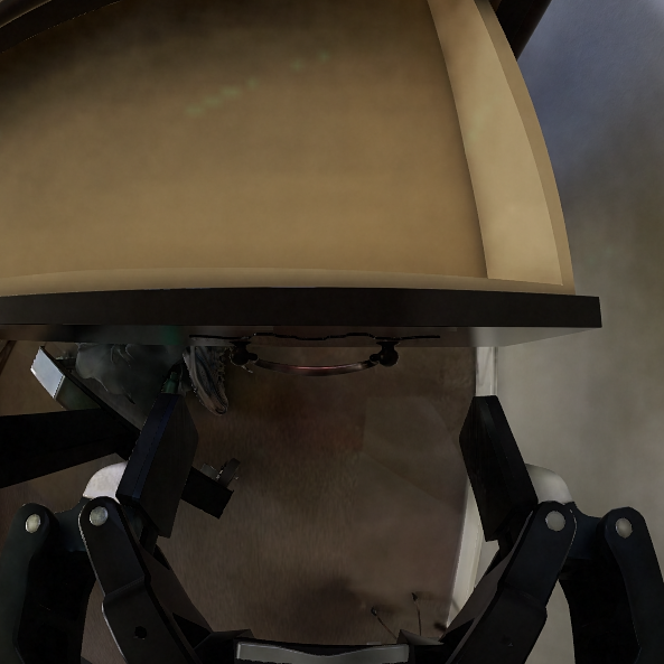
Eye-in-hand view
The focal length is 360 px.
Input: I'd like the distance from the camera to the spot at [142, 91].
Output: ~199 mm.
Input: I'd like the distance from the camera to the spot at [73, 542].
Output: ~59 mm.
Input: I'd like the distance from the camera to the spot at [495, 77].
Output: ~139 mm.
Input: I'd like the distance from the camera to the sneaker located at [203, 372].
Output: ~741 mm.
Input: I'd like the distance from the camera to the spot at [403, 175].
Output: ~192 mm.
